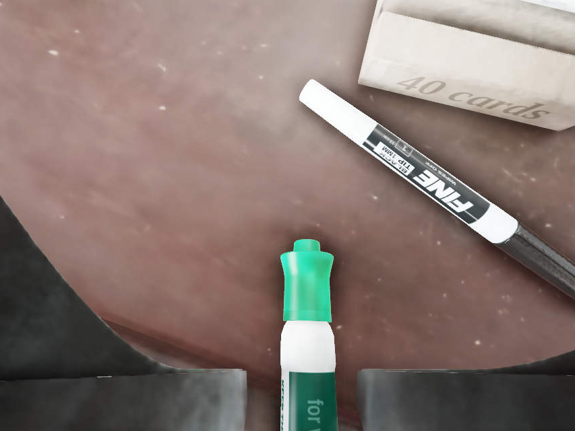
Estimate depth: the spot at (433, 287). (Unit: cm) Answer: It's roughly 11.6 cm from the lens.
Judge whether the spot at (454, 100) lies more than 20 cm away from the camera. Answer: No.
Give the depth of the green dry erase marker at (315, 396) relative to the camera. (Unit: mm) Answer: The green dry erase marker at (315, 396) sits about 83 mm away.
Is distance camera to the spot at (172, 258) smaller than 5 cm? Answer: No.
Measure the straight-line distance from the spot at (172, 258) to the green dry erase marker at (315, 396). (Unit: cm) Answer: approx 6.8 cm
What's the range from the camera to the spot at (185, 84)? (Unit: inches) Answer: Maybe 4.7 in.
